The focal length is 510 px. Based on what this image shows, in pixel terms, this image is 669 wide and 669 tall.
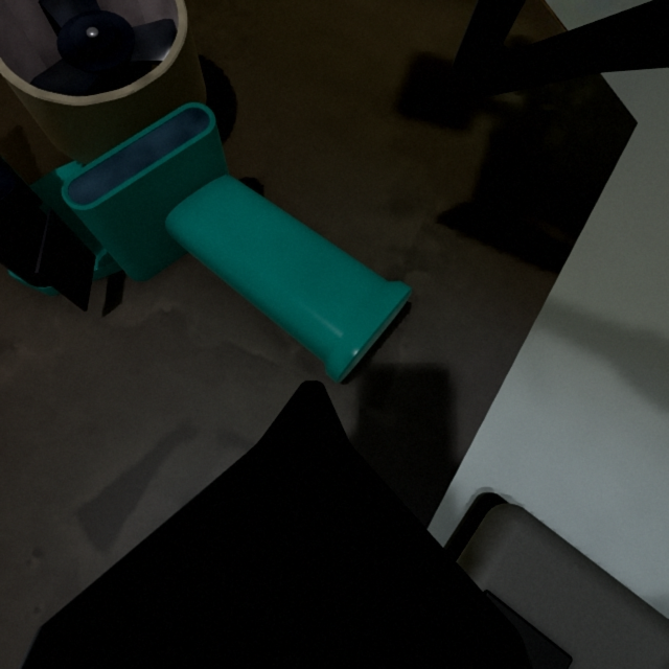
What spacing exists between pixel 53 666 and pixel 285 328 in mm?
189

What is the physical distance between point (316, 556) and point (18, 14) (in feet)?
0.926

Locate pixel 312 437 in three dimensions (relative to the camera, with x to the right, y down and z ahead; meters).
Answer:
(-0.004, 0.017, 0.084)

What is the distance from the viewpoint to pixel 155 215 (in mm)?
223

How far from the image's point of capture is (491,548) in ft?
2.543

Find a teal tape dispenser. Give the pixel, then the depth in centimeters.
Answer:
(129,189), 19.8 centimeters

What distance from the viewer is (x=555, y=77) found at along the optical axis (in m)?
0.136

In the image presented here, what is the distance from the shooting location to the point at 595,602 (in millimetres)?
756

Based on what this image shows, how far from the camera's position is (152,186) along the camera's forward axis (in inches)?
8.11

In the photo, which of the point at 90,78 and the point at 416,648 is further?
the point at 90,78

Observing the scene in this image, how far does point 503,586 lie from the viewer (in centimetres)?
75.5

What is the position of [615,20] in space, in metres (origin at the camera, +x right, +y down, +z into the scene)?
(0.066, -0.074, 0.121)

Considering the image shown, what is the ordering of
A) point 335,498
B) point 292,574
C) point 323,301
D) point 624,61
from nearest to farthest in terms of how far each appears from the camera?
point 335,498
point 292,574
point 624,61
point 323,301

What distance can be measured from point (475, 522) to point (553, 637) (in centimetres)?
19.0

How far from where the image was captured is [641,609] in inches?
29.98

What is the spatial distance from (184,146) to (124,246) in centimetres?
5.3

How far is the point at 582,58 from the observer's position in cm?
12.6

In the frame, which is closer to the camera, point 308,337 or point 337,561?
point 337,561
